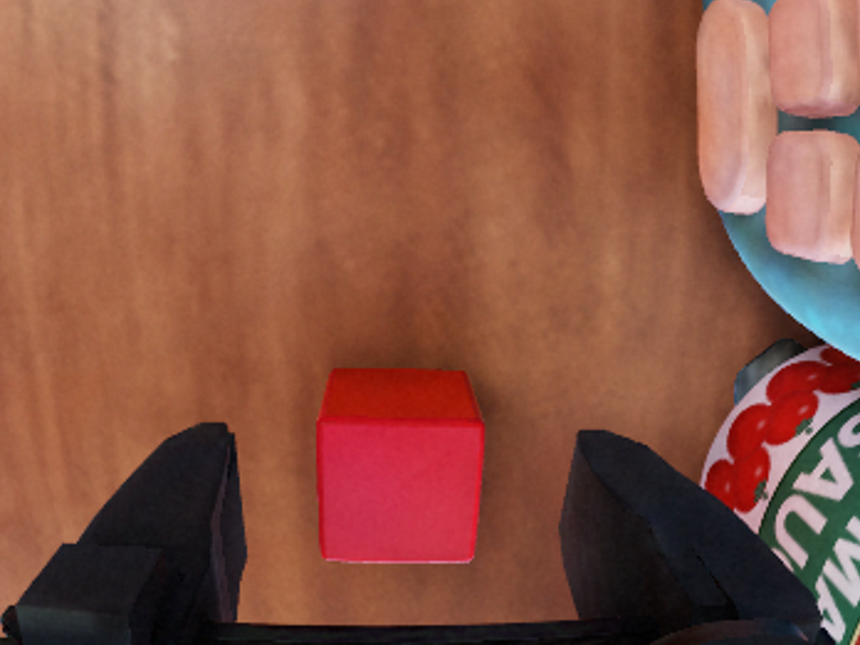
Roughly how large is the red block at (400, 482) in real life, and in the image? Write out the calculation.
Real size ≈ 3.9 cm
Edges: (400, 368), (400, 562)
Size in the image = 562 - 368 = 194 px
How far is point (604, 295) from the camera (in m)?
0.14
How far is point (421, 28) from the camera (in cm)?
11.7
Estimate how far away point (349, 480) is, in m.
0.12
